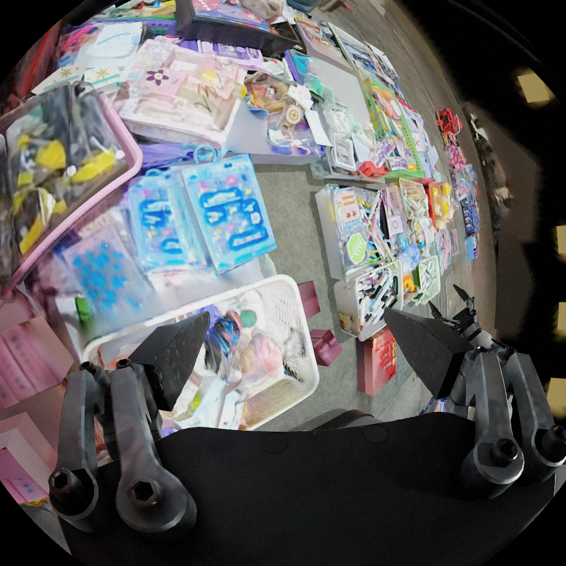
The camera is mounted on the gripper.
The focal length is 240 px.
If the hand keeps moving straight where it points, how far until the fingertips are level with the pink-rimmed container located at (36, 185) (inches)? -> 1.4
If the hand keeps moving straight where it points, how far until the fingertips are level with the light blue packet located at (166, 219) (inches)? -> 6.2
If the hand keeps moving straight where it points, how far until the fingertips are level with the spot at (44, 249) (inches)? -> 1.5
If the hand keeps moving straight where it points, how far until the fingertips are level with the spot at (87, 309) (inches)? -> 3.0
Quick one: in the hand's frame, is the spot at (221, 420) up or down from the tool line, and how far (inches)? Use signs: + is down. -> +6.0
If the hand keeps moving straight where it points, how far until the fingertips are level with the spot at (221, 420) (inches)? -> 1.9
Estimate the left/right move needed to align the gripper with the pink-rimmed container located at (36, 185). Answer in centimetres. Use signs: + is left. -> +25.8
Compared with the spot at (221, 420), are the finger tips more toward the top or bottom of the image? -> top
